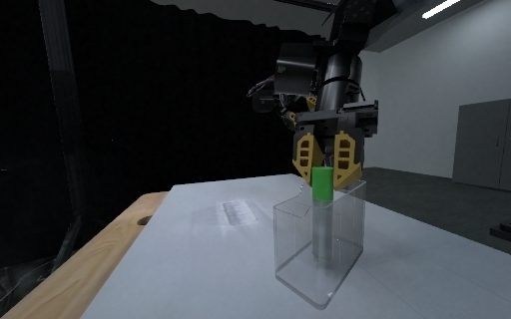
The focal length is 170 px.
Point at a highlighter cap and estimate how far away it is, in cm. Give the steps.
Position in the image: (325, 175)
Opposite edges: (322, 166), (322, 200)
Size in pixels = 200 − 166 = 34 px
True size ≈ 4.0 cm
Depth = focal length × true size / size in pixels = 170 × 4.0 / 34 = 20.0 cm
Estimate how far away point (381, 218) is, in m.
0.333
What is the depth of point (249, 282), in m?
0.194
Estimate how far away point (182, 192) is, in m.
0.549
